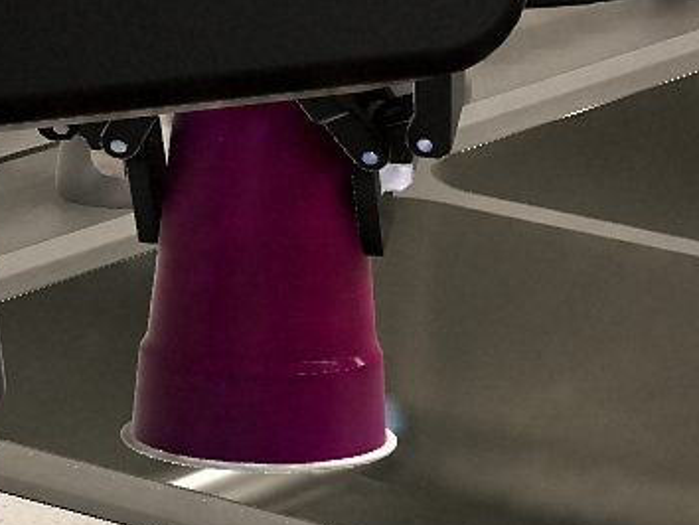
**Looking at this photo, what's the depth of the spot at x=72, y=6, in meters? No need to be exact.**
From where the picture was taken, the spot at x=72, y=6 is about 0.6m away.

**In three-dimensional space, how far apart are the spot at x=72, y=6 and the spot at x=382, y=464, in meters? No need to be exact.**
Going straight from the spot at x=72, y=6 to the spot at x=382, y=464 covers 1.5m.

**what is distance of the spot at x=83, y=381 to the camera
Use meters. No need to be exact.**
Relative to the camera, the spot at x=83, y=381 sits at a depth of 2.0m.

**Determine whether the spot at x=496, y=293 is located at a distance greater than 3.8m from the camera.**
Nope.

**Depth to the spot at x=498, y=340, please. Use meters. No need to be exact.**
Along the camera's viewing axis, the spot at x=498, y=340 is 2.1m out.

